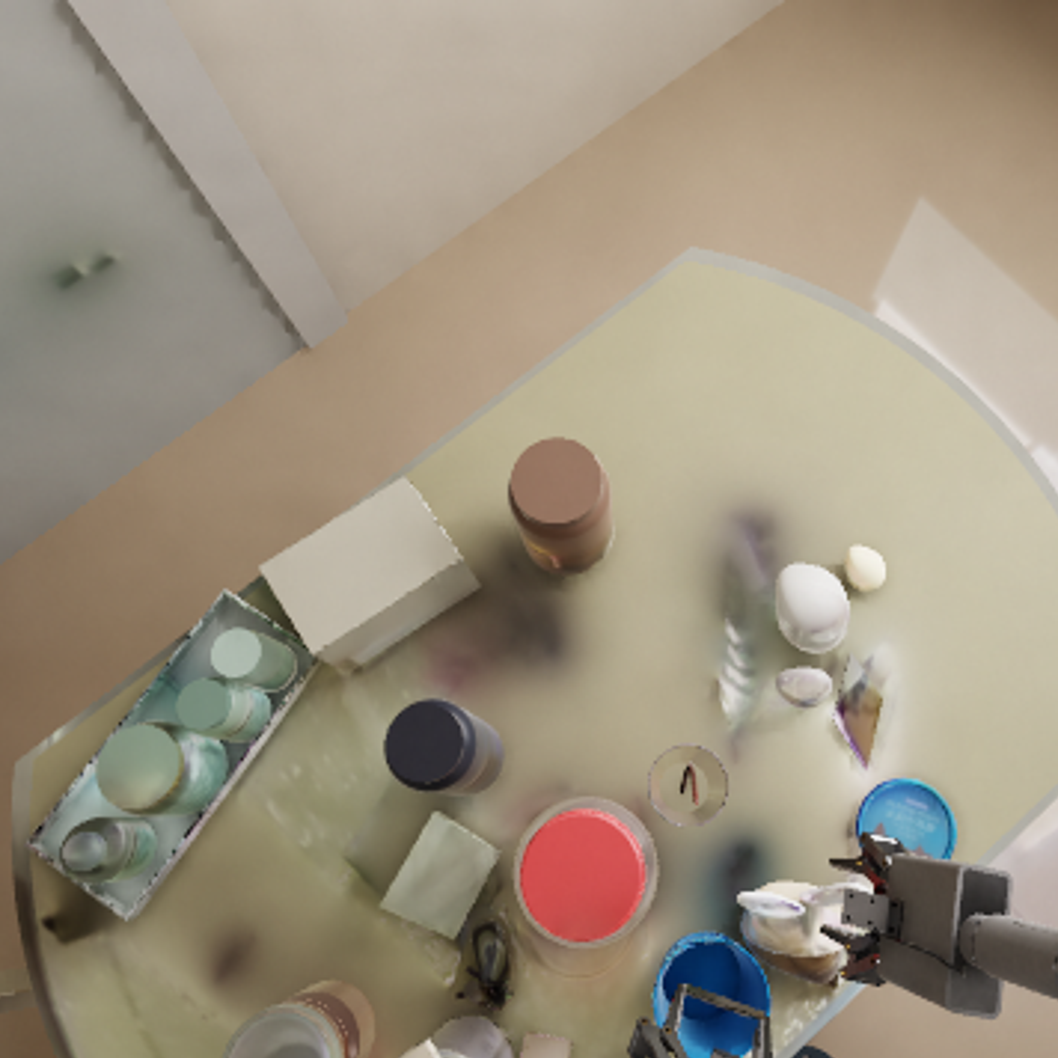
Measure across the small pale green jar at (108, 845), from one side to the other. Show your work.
Physical size ≈ 6.7 cm
Edges: (108, 818), (108, 882)
Apparent size = 882 - 818 = 64 px
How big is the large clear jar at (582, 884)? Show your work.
Physical size ≈ 12.0 cm
Edges: (582, 808), (582, 942)
Apparent size = 942 - 808 = 134 px
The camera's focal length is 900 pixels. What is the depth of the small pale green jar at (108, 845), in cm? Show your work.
Depth = focal length · physical size / apparent size = 900 · 6.7 / 64 = 94.2 cm
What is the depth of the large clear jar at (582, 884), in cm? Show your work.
Depth = focal length · physical size / apparent size = 900 · 12.0 / 134 = 80.6 cm
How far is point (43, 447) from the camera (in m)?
1.753
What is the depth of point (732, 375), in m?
1.202
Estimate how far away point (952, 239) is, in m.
2.151
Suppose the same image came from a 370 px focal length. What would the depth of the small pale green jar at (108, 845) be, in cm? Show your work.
Depth = focal length · physical size / apparent size = 370 · 6.7 / 64 = 38.7 cm
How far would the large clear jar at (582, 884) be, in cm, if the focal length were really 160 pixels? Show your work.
Depth = focal length · physical size / apparent size = 160 · 12.0 / 134 = 14.3 cm
